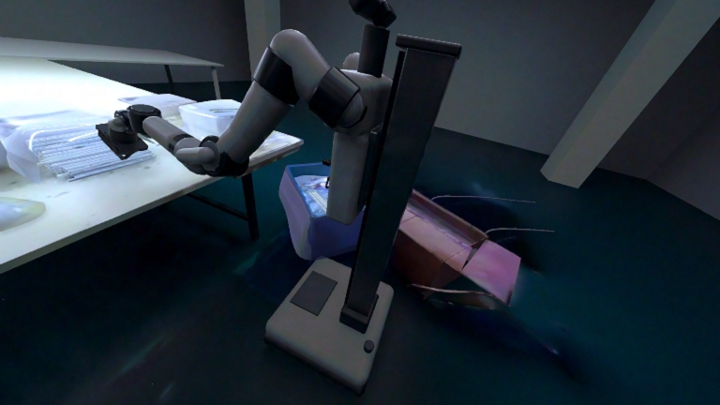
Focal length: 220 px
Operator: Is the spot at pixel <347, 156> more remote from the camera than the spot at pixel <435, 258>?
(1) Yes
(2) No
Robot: 2
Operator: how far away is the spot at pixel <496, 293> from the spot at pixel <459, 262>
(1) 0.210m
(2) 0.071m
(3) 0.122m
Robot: 1
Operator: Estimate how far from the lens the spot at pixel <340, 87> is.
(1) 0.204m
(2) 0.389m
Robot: 2
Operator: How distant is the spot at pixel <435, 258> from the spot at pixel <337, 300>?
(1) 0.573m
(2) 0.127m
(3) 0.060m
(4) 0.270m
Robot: 1
